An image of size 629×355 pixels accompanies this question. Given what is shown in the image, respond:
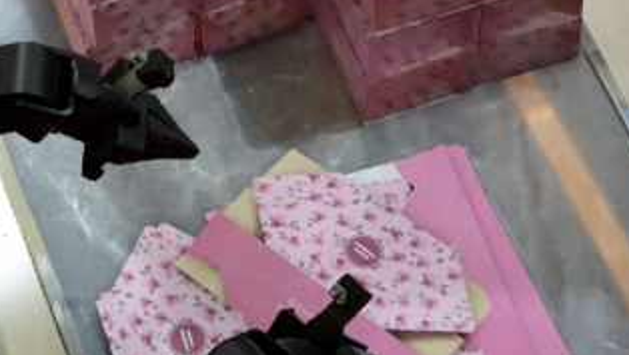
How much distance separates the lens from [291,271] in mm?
2592

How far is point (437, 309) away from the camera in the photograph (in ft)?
8.455

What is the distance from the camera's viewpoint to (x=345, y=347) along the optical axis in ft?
7.853

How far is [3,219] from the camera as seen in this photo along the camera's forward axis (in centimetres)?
353.6

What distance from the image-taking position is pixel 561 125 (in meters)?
2.729

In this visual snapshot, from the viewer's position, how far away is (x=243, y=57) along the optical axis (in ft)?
9.115

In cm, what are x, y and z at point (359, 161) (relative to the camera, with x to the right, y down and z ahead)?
(4.5, -1.6, 270.5)

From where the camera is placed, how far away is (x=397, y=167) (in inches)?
105.76

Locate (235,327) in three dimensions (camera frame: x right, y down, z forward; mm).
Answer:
(-76, 145, 2582)

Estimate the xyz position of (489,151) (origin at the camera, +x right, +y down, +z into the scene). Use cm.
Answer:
(17.7, -2.6, 271.1)

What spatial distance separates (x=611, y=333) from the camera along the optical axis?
259.2 cm

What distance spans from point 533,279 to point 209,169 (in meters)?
0.346

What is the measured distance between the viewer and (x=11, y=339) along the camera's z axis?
11.263 ft

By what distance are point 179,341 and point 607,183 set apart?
1.525ft
